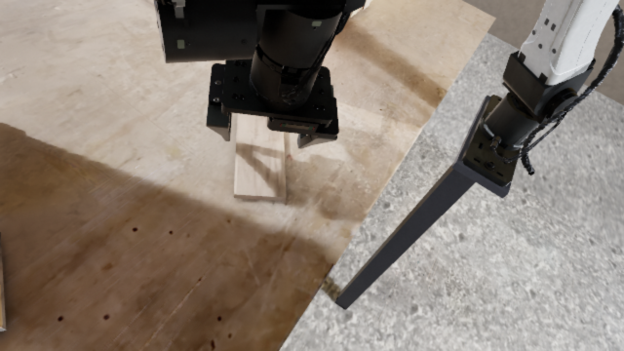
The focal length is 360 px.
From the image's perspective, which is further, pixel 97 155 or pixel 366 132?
pixel 366 132

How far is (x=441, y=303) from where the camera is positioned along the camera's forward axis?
1.228 metres

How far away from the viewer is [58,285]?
0.293 metres

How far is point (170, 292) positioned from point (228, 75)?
19.9 cm

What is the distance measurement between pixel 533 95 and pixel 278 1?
36.6 cm

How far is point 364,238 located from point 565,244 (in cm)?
93.2

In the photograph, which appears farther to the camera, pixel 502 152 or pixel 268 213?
pixel 502 152

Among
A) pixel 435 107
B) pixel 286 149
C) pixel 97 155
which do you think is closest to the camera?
pixel 97 155

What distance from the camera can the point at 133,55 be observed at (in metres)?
0.478

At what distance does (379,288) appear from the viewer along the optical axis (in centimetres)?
121.2

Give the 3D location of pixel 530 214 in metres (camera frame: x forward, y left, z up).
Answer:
(1.602, -0.977, -0.172)

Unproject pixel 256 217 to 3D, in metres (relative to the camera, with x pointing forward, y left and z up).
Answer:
(0.376, 0.058, -0.044)

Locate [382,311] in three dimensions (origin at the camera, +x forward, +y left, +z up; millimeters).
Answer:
(1166, -230, -442)

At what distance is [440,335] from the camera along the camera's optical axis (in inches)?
45.63

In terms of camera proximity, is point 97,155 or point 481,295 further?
point 481,295

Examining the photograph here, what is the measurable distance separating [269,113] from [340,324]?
95.6 centimetres

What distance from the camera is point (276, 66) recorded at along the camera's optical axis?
0.911 ft

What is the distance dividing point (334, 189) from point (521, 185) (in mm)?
1601

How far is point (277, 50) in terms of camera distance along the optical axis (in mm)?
263

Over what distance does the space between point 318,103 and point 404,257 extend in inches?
42.57

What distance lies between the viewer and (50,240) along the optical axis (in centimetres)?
31.3

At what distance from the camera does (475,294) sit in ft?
4.196

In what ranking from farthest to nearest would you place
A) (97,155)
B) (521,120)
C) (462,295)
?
(462,295), (521,120), (97,155)
